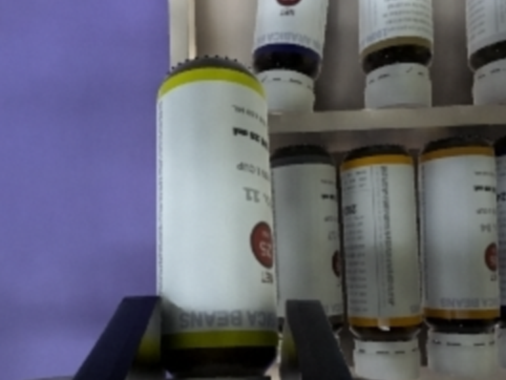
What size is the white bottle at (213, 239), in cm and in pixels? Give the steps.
Actual size ≈ 6.3 cm
Endpoints: (204, 55), (221, 377)
Apparent size = √((221 − 204)² + (377 − 55)²) = 322 px
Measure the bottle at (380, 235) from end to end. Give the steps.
Actual size ≈ 6.4 cm
Endpoints: (375, 145), (386, 341)
Apparent size = √((386 − 375)² + (341 − 145)²) = 196 px
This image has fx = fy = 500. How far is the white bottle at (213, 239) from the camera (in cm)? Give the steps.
Distance from the camera = focal length × actual size / apparent size = 500 × 6.3 / 322 = 9.8 cm
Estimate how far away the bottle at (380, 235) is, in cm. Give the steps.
Distance from the camera = focal length × actual size / apparent size = 500 × 6.4 / 196 = 16.3 cm
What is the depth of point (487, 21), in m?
0.164
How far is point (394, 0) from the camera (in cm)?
16.1
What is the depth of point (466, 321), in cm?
15.8
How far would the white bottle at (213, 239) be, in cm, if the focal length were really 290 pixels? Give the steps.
Distance from the camera = focal length × actual size / apparent size = 290 × 6.3 / 322 = 5.7 cm
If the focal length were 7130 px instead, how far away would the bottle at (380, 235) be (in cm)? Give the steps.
Distance from the camera = focal length × actual size / apparent size = 7130 × 6.4 / 196 = 232.8 cm
